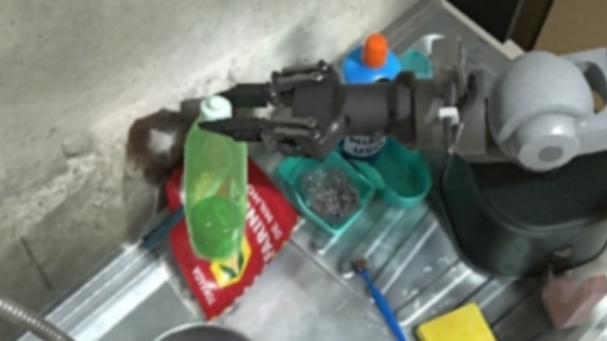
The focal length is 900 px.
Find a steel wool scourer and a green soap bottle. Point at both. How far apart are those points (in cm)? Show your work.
Steel wool scourer: at (314, 186), depth: about 115.7 cm
Green soap bottle: at (220, 181), depth: about 88.0 cm
Gap across the image: about 5.7 cm
Depth gap = 115.7 - 88.0 = 27.7 cm
Straight-line distance = sqrt(gap across the image^2 + depth gap^2) = sqrt(5.7^2 + 27.7^2) = 28.3 cm
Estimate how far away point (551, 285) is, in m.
1.16
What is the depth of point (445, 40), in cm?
75.5
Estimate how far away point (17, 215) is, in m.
0.90
